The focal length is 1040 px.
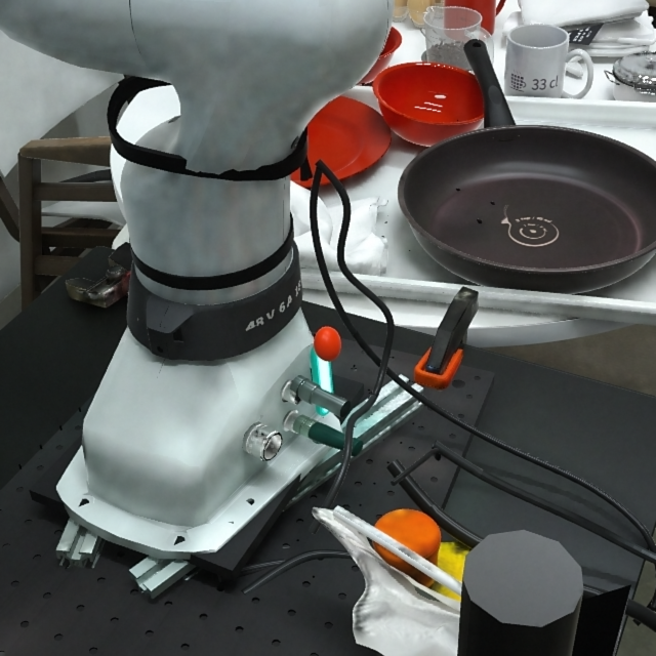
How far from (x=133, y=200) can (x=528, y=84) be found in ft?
2.862

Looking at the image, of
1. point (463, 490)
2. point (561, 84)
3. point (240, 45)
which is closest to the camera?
point (240, 45)

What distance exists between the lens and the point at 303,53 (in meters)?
0.550

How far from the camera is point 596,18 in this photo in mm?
1516

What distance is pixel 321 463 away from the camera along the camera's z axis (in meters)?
0.771

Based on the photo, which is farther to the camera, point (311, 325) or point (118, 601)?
point (311, 325)

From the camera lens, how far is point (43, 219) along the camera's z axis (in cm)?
228.1

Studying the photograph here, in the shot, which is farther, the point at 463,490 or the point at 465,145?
the point at 465,145

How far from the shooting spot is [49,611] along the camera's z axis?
0.694 metres

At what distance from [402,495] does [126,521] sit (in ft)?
0.658

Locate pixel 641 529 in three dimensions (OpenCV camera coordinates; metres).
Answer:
(0.222, 0.142, 0.738)

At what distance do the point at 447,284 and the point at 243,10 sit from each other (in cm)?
57.9

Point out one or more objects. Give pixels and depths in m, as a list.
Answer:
- white mug (540,60): 1.375 m
- dark frying pan (515,221): 1.211 m
- white folded cloths (580,36): 1.521 m

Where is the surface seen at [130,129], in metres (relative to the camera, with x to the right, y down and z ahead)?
(-0.273, -0.274, 1.443)

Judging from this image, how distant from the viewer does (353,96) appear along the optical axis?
1448 mm

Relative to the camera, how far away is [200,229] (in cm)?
65.2

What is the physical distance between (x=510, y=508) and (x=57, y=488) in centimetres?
33.1

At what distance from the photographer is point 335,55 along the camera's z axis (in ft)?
1.816
